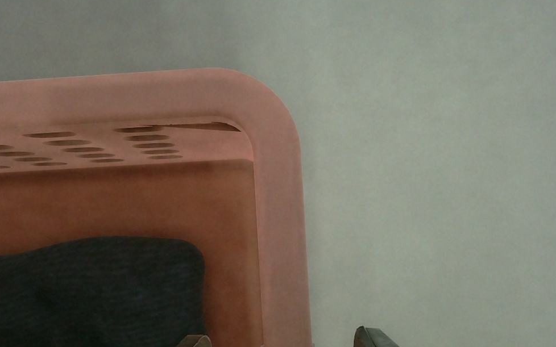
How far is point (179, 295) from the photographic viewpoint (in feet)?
0.563

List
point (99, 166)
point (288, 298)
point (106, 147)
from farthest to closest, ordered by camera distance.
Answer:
1. point (99, 166)
2. point (106, 147)
3. point (288, 298)

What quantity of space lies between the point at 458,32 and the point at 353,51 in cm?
3.3

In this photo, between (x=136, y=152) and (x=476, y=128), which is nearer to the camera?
(x=136, y=152)

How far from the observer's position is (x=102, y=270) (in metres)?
0.167

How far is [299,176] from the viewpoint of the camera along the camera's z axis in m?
0.119

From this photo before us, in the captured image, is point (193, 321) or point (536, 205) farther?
point (536, 205)

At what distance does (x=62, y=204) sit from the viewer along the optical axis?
0.211 m

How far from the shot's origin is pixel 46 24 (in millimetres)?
214

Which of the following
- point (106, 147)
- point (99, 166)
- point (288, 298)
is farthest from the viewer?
point (99, 166)

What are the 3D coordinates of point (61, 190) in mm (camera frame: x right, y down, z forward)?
(-69, 5, 211)

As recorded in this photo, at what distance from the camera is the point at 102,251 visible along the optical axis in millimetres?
172

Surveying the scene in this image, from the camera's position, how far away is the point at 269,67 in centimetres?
21.0

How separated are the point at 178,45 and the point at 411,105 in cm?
7.7

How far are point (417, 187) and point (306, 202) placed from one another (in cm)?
3.5

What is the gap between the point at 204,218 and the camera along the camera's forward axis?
20.8 centimetres

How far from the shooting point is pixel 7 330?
162 millimetres

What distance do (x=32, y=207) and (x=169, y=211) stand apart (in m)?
0.044

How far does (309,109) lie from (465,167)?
0.171 ft

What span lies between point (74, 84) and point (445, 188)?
4.96 inches

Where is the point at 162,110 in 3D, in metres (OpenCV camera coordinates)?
(-0.021, -0.011, 0.120)

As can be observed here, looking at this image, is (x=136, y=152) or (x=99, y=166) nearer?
(x=136, y=152)

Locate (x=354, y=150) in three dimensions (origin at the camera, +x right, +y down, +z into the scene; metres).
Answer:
(0.024, -0.007, 0.208)
